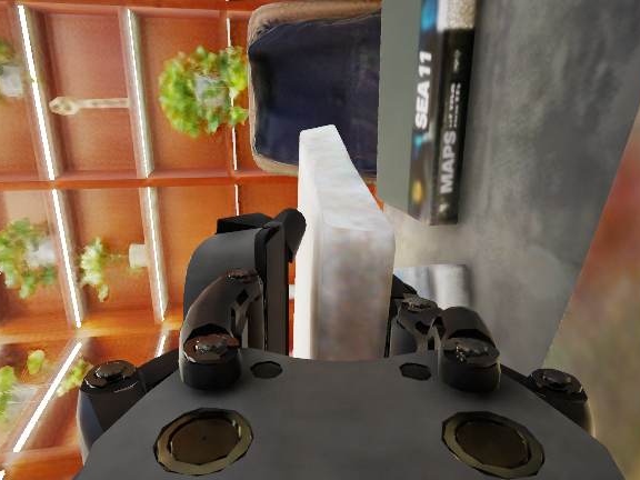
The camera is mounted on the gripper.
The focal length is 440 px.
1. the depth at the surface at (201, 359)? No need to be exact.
7 centimeters
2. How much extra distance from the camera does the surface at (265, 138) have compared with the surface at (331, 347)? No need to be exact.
89 centimeters
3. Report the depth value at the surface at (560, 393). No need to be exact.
9 centimeters
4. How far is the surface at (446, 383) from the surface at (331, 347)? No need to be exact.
5 centimeters
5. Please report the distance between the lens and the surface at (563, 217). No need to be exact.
26 centimeters
